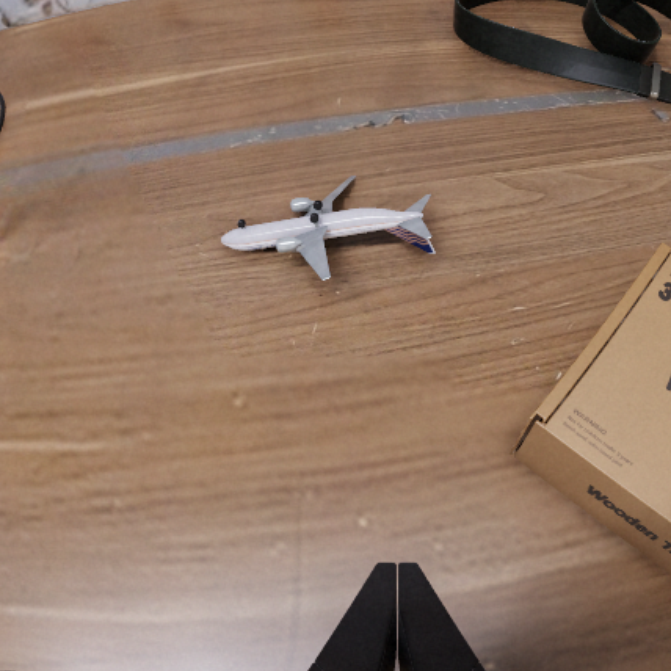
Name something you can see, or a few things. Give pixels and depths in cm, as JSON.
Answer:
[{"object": "small grey toy", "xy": [328, 224], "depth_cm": 39.4}]

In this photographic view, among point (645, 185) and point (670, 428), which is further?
point (645, 185)

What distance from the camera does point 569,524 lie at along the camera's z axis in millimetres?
319

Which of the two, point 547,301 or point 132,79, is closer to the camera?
point 547,301

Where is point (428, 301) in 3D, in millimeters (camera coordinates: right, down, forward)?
(60, -21, 394)

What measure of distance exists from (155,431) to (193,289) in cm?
10.3

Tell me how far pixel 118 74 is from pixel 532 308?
43.9cm

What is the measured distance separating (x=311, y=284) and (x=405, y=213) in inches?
3.06

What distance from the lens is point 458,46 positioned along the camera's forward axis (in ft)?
1.689

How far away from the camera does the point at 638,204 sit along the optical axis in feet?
1.361

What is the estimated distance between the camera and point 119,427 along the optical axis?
1.214 feet

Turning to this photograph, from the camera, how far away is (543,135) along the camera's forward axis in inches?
17.88

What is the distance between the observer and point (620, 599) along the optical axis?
0.295 m

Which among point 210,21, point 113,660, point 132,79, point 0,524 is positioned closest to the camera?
point 113,660

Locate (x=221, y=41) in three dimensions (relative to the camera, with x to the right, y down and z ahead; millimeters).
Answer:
(-116, -281, 545)

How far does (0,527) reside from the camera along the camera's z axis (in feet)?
1.123

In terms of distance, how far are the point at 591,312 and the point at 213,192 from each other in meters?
0.286

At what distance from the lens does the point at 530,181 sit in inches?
17.05
